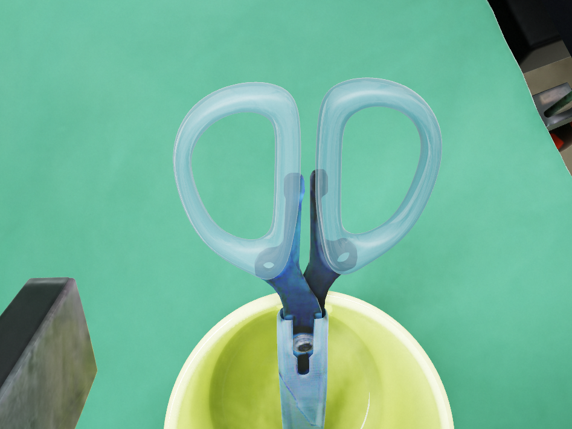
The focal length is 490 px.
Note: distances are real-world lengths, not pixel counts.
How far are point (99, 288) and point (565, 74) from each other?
1.15 m

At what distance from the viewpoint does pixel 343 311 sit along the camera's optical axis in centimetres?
19.4

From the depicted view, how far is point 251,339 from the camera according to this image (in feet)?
0.77

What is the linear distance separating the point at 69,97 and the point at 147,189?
6.7cm

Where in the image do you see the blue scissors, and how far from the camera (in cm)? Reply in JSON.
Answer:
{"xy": [339, 246], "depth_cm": 13.3}

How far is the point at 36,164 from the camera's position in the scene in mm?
258

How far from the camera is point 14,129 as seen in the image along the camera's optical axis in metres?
0.26

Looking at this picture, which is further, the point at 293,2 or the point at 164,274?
the point at 293,2

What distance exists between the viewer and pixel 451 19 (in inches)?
11.11

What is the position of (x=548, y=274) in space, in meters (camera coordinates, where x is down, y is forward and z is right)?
(0.030, 0.251, 0.133)

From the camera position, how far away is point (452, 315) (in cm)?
24.4

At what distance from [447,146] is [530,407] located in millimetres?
135

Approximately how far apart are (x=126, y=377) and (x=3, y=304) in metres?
0.07

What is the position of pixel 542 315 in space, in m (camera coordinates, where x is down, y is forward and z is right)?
(0.050, 0.246, 0.128)

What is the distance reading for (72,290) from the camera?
0.245ft

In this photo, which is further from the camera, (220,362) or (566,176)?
(566,176)

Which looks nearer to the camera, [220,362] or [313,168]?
[220,362]

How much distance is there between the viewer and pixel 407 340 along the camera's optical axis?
150 mm
